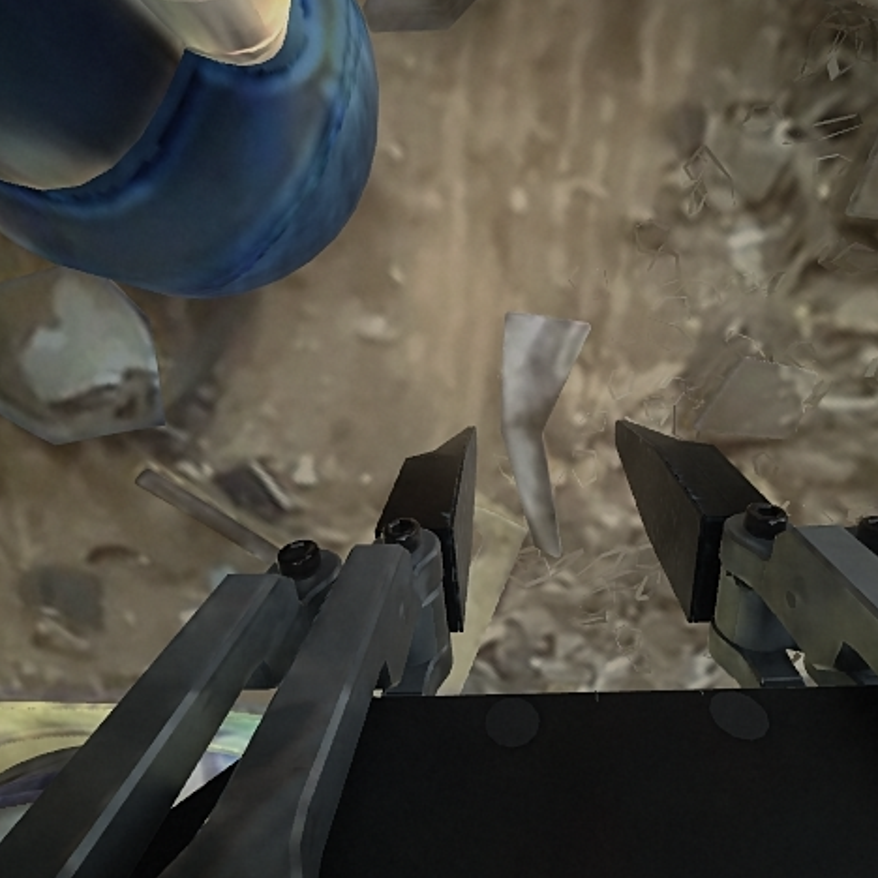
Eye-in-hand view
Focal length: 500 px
My camera shows the flat grey shard @ 6,353; should I move up or down in this frame to point straight at it?

up

Are my fingertips within 100 millimetres of the surface at 47,719? (Y/N)

N

How far to go forward till I'm level with the flat grey shard @ 6,353, in mm? Say it as you would aloud.

twelve millimetres

Measure the sideways offset of the flat grey shard @ 6,353 from the jaws. [mm] Say it as you would aloud.

left by one hundred forty-nine millimetres

